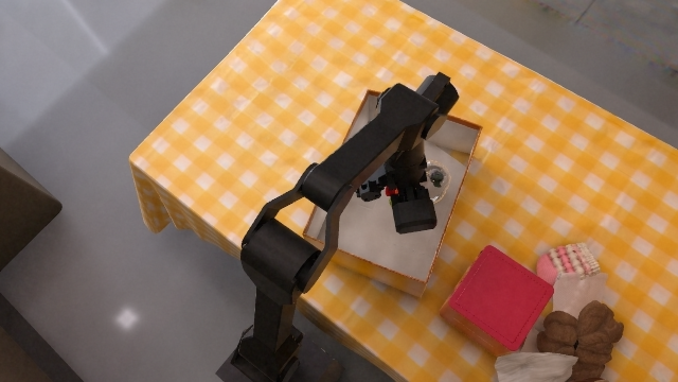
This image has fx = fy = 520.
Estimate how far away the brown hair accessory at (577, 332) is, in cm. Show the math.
Physical span ≈ 11.7 cm
Opposite edges: (551, 312), (611, 360)
Span in the image = √((611 - 551)² + (360 - 312)²) = 77 px
Distance = focal length × physical span / span in the image = 520 × 11.7 / 77 = 79.0 cm
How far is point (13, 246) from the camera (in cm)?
134.3
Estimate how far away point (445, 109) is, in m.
0.723
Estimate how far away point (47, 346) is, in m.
1.280
